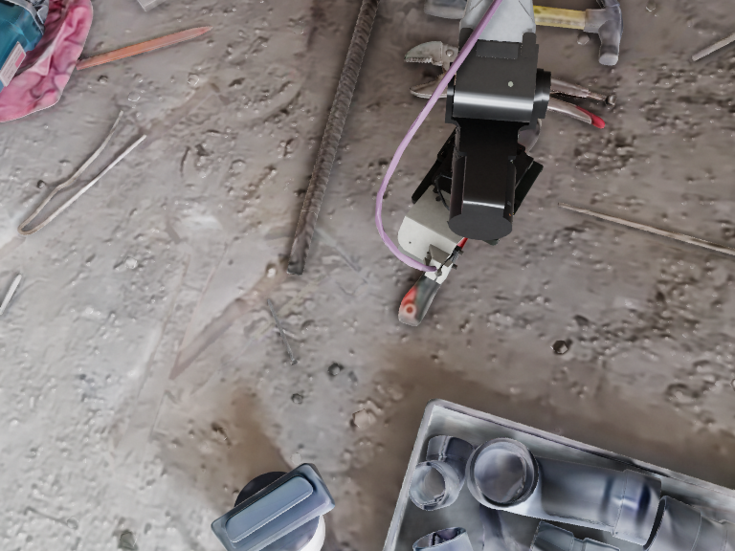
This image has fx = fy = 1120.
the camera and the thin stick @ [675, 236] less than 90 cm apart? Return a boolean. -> false
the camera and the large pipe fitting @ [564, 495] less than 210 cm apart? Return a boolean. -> true
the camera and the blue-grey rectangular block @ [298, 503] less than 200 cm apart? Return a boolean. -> true
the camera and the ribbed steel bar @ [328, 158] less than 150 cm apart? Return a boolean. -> true
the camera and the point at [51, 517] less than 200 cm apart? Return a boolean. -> true
